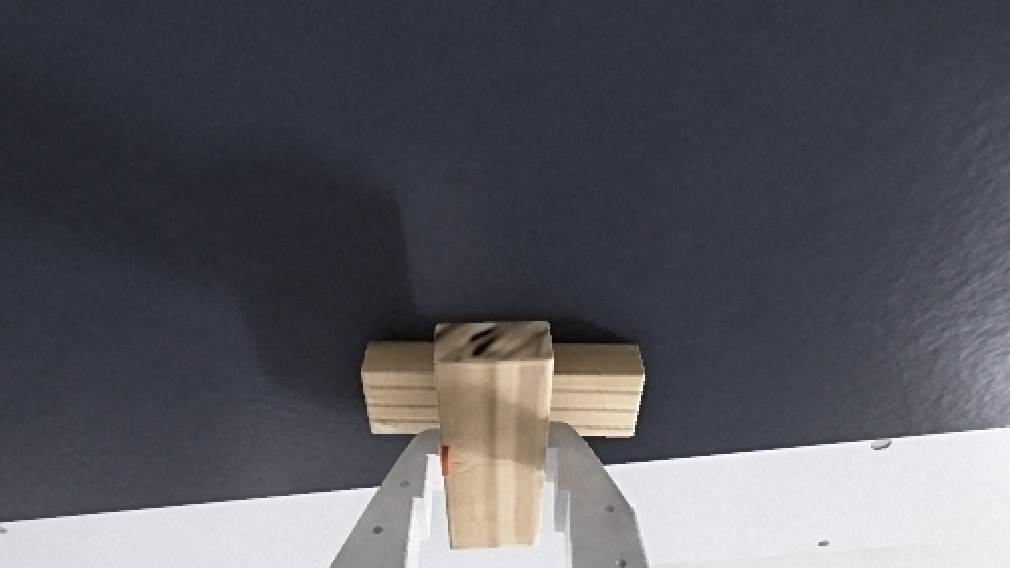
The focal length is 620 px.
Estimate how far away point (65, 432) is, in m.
0.168
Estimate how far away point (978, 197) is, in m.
0.122
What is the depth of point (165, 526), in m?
0.198
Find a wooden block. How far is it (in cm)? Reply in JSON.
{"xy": [502, 478], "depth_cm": 13.0}
